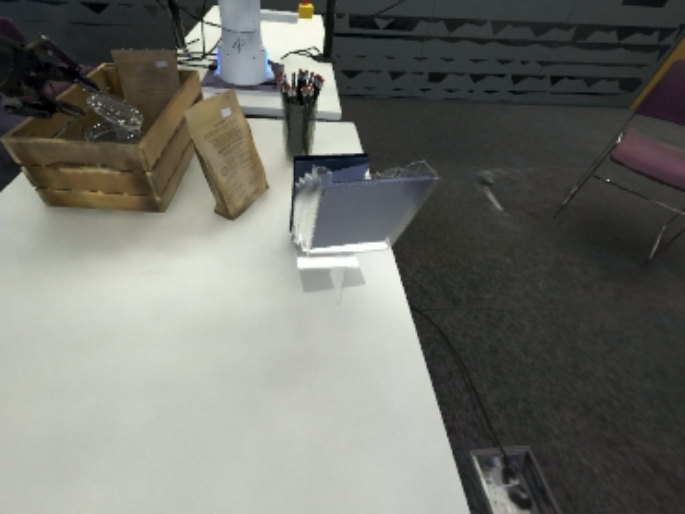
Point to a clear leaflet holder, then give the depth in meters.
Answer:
(322,265), 0.541 meters

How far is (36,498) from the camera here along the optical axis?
0.301 m

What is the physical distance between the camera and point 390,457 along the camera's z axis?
0.382 m

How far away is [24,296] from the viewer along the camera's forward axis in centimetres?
42.2

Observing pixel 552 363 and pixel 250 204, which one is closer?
pixel 250 204

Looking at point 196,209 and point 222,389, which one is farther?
point 196,209

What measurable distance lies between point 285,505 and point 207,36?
1563mm

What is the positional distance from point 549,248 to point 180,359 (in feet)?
6.218

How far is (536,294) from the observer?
157.0 cm

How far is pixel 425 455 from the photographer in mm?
390

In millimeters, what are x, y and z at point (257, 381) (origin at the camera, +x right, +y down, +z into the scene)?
(-112, 154, 407)

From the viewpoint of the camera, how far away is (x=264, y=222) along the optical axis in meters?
0.590

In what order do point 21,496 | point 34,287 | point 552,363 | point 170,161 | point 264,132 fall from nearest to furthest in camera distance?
point 21,496
point 34,287
point 170,161
point 264,132
point 552,363

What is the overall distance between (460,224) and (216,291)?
159.8cm

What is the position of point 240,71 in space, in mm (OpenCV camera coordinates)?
(-306, -552, 870)

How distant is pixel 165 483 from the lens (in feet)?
1.077

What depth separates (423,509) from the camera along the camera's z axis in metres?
0.358

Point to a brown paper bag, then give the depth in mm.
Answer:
[244, 174], 573 mm

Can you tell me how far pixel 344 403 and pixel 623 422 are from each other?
131.7 cm
